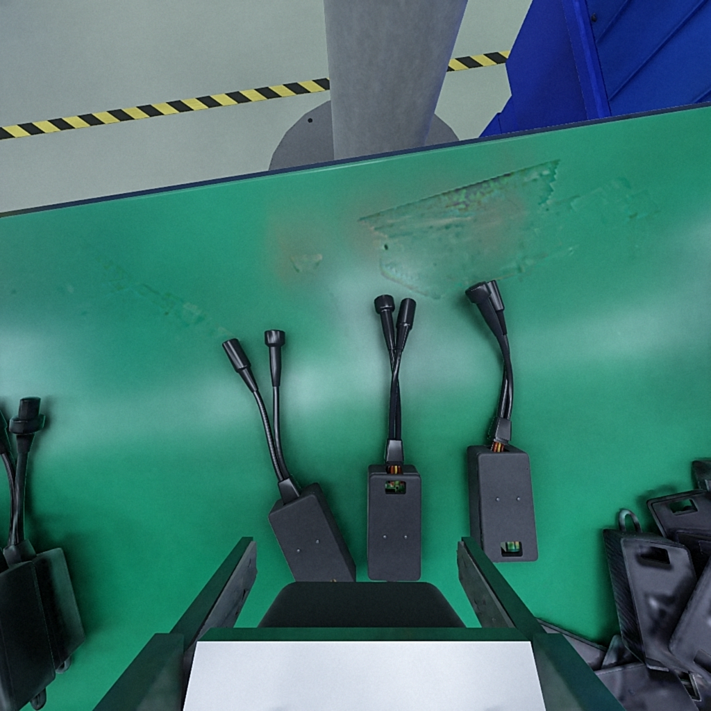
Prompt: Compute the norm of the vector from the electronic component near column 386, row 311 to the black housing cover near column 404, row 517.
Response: 13.8 cm

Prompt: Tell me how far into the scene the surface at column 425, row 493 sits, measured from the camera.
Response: 17.6 cm

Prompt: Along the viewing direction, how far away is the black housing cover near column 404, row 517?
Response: 15.8 cm

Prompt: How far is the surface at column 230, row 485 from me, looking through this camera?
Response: 17.6 cm

